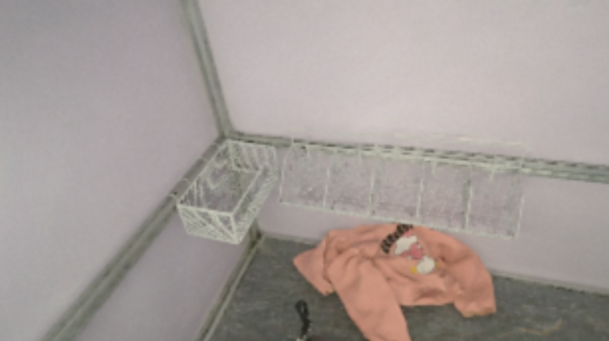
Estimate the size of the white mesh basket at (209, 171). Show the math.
Real span ≈ 28.5 cm
Edge pixels: (198, 235), (252, 143)
Span in the image = √((252 − 198)² + (235 − 143)²) = 107 px
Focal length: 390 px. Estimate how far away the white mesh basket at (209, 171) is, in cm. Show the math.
Distance from the camera = focal length × real span ÷ span in the image = 390 × 28.5 ÷ 107 = 103.9 cm
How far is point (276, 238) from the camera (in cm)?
130.1
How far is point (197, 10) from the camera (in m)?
0.859
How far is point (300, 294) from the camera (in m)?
1.137
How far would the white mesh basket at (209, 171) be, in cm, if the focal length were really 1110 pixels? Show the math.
Distance from the camera = focal length × real span ÷ span in the image = 1110 × 28.5 ÷ 107 = 295.7 cm
